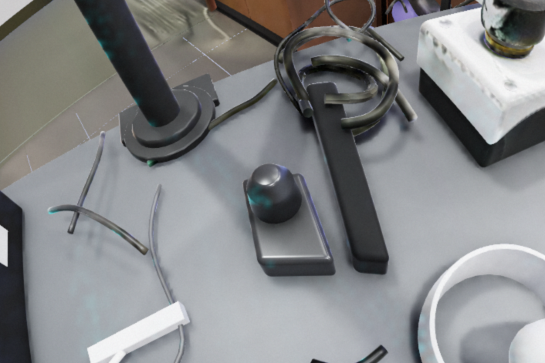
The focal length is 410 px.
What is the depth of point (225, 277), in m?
0.222
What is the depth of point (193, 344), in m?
0.207
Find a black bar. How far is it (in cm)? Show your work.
Pixel: (344, 168)
Edges: (331, 183), (364, 174)
Apparent size = sqrt((364 - 331)^2 + (183 - 174)^2) = 34 px
Physical size: about 1.8 cm
Depth = focal length * physical size / apparent size = 410 * 1.8 / 34 = 21.7 cm
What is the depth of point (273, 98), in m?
0.280
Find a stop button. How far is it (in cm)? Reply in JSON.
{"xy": [496, 55], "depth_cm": 19.1}
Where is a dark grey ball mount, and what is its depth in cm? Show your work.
Pixel: (271, 199)
Edges: (276, 164), (298, 276)
Apparent size = sqrt((298 - 276)^2 + (276 - 164)^2) = 114 px
Physical size: about 5.8 cm
Depth = focal length * physical size / apparent size = 410 * 5.8 / 114 = 20.9 cm
